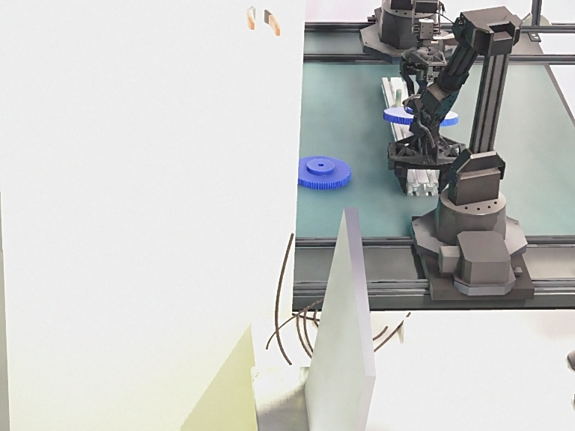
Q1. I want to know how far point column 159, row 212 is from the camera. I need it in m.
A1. Point column 159, row 212 sits about 3.31 m away.

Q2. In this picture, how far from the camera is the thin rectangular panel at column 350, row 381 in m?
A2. The camera is 2.78 m from the thin rectangular panel at column 350, row 381.

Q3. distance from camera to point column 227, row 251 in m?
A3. It's 3.35 m away.

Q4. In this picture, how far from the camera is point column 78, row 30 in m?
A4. Roughly 3.14 m.

